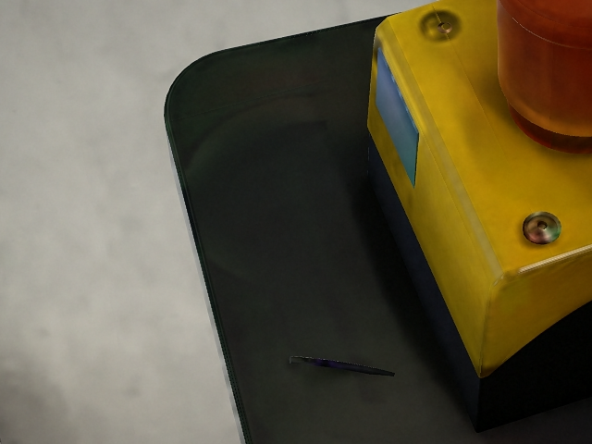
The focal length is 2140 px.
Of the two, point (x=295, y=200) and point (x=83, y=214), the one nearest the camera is point (x=295, y=200).
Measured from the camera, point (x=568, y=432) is 46cm away.
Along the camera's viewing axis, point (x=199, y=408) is 126cm out.
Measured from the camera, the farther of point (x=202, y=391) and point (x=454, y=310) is point (x=202, y=391).
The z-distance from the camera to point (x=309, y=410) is 47cm.
